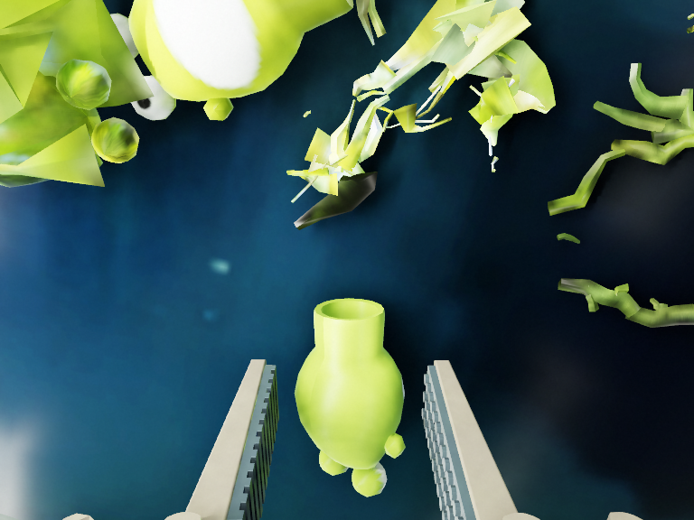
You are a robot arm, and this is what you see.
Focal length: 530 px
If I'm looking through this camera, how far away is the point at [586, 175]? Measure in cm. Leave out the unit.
14.2
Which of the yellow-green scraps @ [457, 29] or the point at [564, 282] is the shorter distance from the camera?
yellow-green scraps @ [457, 29]
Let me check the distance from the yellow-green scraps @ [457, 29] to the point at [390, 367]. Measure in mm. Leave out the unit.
90
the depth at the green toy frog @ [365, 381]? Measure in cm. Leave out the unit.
14.3
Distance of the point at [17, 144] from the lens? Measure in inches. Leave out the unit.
4.5
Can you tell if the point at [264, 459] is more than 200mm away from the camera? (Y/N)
N
